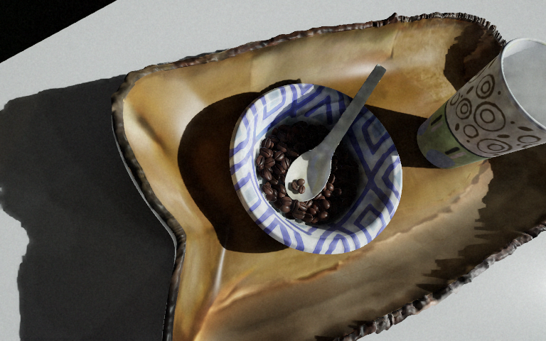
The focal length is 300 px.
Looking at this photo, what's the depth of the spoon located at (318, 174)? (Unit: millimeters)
about 279 mm

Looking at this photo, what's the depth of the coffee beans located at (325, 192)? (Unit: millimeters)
about 276 mm

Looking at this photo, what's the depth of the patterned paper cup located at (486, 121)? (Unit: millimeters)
about 243 mm

